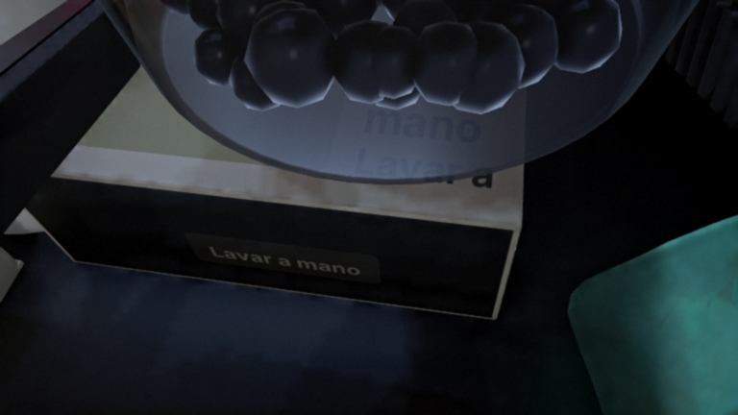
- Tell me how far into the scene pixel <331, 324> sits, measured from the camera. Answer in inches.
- 6.0 in
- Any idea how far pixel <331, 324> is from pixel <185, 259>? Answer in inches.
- 1.6 in
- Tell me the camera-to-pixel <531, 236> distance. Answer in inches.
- 6.5 in
